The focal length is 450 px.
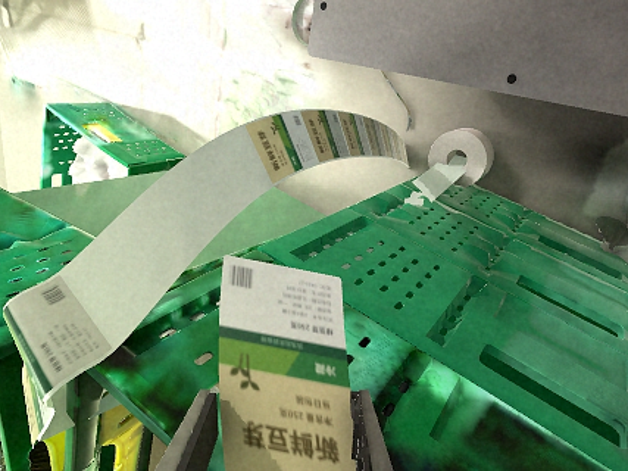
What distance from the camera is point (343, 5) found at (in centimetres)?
54.6

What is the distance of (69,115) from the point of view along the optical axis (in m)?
1.312

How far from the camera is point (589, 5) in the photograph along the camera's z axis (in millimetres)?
420

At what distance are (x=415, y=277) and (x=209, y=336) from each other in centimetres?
26.0

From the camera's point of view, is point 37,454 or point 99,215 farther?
point 99,215

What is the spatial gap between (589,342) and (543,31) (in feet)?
1.092

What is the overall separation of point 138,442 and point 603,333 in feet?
1.693

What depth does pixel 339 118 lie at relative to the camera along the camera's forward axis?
0.539m

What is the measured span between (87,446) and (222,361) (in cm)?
25.1

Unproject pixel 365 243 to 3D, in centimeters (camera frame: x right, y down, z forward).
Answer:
(6.3, 1.0, 55.0)

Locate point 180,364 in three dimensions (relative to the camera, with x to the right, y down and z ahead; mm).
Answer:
(-92, 88, 311)

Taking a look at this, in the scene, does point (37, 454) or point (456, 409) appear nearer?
point (456, 409)

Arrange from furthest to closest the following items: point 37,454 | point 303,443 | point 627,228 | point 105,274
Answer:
point 627,228
point 37,454
point 105,274
point 303,443

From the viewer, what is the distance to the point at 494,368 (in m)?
0.581

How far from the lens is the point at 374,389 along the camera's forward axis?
13.36 inches

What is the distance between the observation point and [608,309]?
57.7cm

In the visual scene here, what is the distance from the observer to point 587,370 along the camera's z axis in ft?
1.458
